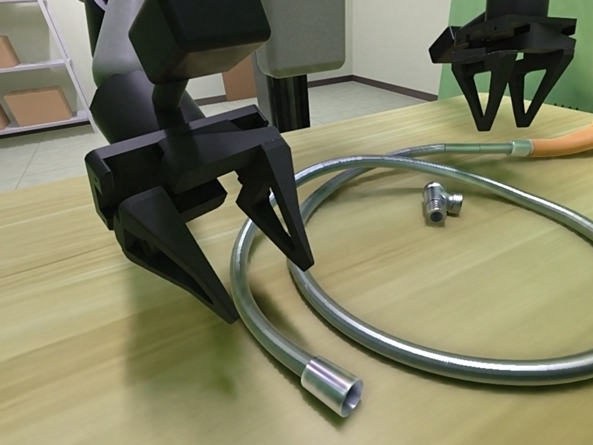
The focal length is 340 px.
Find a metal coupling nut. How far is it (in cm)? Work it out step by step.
Position in the image: (325, 385)
Edges: (304, 369), (358, 401)
Size in pixels = sqrt((358 - 304)**2 + (401 - 369)**2) = 63 px
Real size ~ 3.8 cm
Depth = focal length * real size / size in pixels = 340 * 3.8 / 63 = 20.5 cm
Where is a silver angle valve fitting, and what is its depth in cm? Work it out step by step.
Position in the image: (437, 208)
Edges: (424, 204), (463, 199)
Size in pixels = sqrt((463 - 424)**2 + (204 - 199)**2) = 39 px
Real size ~ 4.1 cm
Depth = focal length * real size / size in pixels = 340 * 4.1 / 39 = 35.7 cm
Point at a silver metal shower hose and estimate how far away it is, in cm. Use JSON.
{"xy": [586, 363], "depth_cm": 20.2}
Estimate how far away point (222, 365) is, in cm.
23.3
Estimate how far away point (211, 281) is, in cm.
17.2
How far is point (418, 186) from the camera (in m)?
0.436
